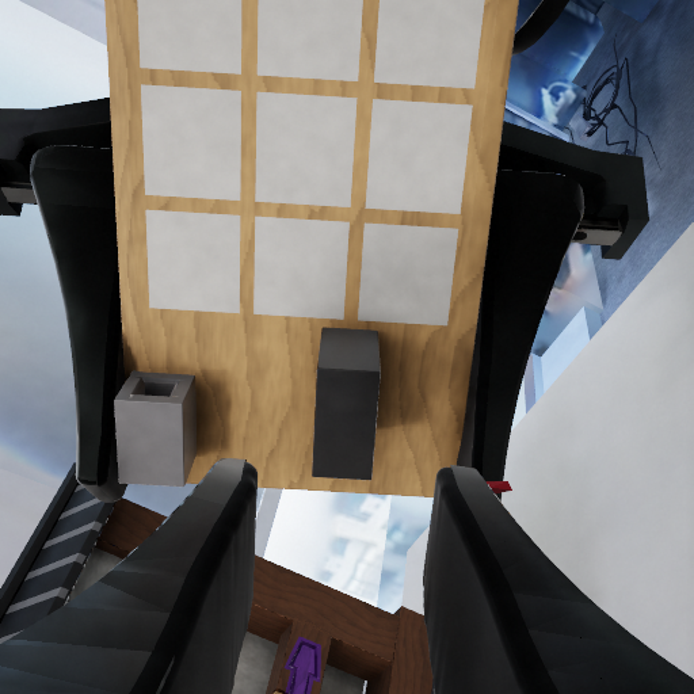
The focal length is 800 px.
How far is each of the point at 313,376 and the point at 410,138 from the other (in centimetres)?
5.4

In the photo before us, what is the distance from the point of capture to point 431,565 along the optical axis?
116mm

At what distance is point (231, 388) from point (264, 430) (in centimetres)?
1.3

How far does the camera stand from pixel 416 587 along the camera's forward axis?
848 millimetres

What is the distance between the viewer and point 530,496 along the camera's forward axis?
697 millimetres

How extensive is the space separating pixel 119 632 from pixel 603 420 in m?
0.608

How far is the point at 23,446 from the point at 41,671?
1.256m

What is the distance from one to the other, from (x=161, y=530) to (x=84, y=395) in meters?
0.082

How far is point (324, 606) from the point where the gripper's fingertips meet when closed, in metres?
0.366

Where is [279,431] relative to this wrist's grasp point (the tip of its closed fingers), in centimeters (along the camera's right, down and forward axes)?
(-1.5, -0.7, 5.9)

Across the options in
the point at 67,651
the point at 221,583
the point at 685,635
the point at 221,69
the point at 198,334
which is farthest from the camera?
the point at 685,635

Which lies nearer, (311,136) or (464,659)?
(464,659)

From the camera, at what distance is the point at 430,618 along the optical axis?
0.115 metres

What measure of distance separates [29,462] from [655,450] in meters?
0.957

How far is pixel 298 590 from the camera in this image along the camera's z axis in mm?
465

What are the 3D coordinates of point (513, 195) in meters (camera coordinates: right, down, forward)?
(0.036, -0.033, 0.176)

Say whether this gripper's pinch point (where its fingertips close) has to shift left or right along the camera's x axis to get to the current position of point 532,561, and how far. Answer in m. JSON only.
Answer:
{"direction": "right", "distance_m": 0.021}

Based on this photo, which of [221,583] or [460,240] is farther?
[460,240]

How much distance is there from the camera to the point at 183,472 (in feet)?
0.555

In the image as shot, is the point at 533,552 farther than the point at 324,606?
No

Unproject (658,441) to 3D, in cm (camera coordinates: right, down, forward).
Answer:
(21.5, 6.5, 55.5)

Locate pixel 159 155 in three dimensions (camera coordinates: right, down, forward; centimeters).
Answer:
(-3.7, -3.8, 15.7)

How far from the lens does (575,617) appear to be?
3.15 inches

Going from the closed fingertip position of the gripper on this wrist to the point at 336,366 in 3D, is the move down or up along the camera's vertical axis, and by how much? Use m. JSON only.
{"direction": "up", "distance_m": 0.022}

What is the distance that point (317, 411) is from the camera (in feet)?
0.507

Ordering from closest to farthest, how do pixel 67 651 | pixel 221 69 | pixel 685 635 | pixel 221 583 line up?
pixel 67 651
pixel 221 583
pixel 221 69
pixel 685 635

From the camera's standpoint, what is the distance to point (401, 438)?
0.181 metres
